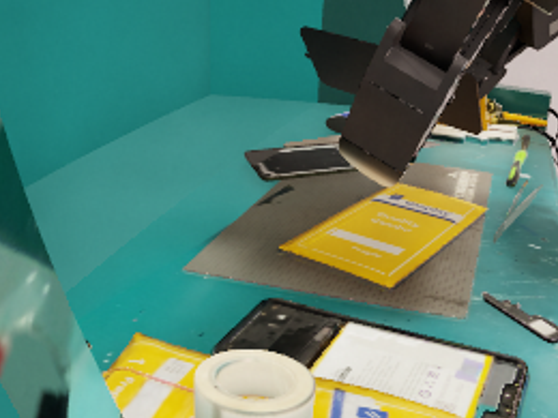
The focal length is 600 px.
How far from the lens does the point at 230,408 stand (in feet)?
0.695

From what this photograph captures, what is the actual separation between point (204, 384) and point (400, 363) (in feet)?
0.406

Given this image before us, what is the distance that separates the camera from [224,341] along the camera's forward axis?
1.084 ft

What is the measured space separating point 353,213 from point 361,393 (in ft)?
0.777

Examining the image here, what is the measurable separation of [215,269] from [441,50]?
0.270 metres

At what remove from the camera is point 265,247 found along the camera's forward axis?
0.443m

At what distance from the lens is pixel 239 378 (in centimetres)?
24.9

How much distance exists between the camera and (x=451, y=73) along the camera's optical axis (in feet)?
0.569

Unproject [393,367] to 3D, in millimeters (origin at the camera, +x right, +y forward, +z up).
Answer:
(59, 302, -83)

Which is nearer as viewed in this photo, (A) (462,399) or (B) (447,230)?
(A) (462,399)

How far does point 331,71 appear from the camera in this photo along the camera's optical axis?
1.632 feet

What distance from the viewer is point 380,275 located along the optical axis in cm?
39.0

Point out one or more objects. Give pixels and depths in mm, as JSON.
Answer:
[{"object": "white tape roll", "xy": [265, 371], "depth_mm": 250}, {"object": "yellow packet", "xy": [421, 226], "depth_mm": 460}, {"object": "grey anti-slip mat", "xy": [241, 251], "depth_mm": 437}]

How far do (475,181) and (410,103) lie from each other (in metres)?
0.419

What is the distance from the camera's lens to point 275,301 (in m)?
0.369

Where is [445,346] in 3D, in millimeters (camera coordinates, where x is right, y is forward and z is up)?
(91, 318, -77)
